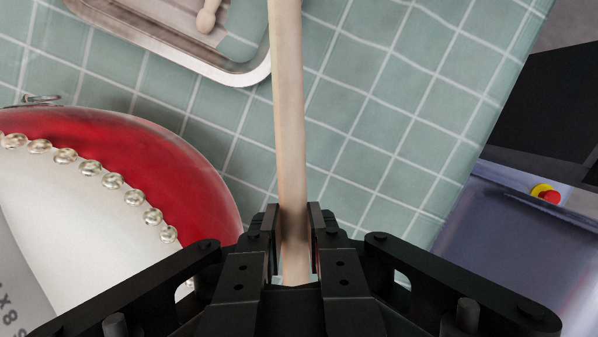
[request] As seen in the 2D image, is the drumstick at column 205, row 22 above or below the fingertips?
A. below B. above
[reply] B
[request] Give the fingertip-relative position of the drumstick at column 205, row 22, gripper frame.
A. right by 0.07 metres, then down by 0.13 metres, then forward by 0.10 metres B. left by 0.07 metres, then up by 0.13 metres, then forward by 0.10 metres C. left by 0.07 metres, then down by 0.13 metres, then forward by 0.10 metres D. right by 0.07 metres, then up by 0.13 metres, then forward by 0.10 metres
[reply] B
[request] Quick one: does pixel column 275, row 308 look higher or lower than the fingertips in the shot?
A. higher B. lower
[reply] B
